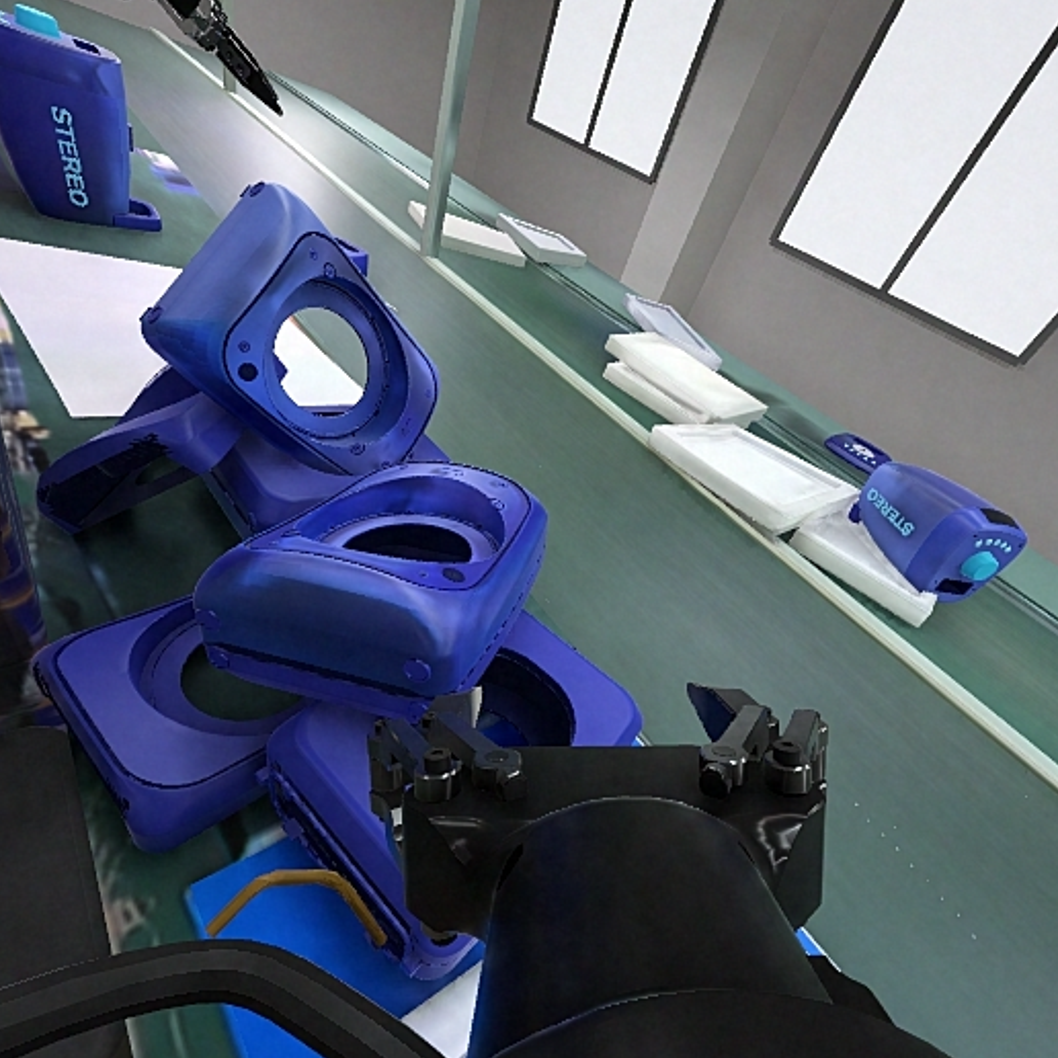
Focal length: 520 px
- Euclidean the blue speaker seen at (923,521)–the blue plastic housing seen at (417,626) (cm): 96
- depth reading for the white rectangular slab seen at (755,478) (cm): 101
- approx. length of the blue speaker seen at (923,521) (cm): 28
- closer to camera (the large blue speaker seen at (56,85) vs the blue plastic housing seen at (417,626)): blue plastic housing
